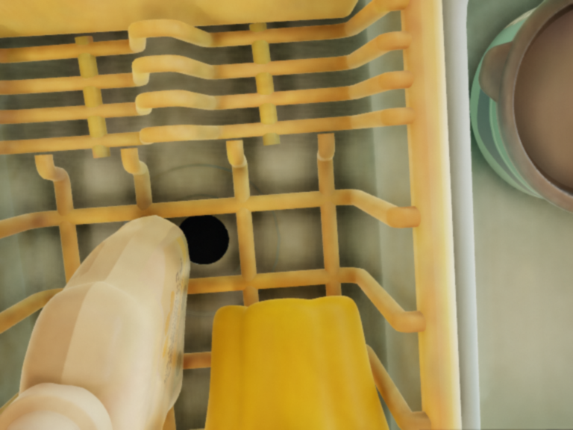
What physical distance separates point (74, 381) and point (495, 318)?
14.5 centimetres

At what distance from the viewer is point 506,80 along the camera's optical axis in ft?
0.541

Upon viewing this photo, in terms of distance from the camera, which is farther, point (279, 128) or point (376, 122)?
point (279, 128)

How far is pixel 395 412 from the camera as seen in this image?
15.0 centimetres

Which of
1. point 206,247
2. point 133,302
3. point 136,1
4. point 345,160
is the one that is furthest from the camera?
point 206,247

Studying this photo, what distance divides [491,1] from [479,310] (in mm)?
98

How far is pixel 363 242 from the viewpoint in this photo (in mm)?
200

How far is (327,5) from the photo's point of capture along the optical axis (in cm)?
16.1

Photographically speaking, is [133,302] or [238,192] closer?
[133,302]

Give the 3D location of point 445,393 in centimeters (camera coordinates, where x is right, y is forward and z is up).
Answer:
(3.6, 14.2, -4.0)

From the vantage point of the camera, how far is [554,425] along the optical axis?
21.3cm

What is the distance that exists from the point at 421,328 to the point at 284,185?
0.239 feet

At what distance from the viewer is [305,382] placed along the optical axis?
150mm

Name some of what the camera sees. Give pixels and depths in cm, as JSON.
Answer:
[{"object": "cleaning liquid bottle", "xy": [133, 337], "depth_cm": 12.0}, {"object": "yellow dish rack", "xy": [163, 20], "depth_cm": 14.4}]

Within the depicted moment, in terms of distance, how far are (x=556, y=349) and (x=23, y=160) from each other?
0.183m

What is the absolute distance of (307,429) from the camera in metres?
0.145

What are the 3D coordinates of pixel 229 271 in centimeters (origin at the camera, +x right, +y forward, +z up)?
(-1.8, 20.3, -1.8)

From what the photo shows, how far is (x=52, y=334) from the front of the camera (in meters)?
0.114
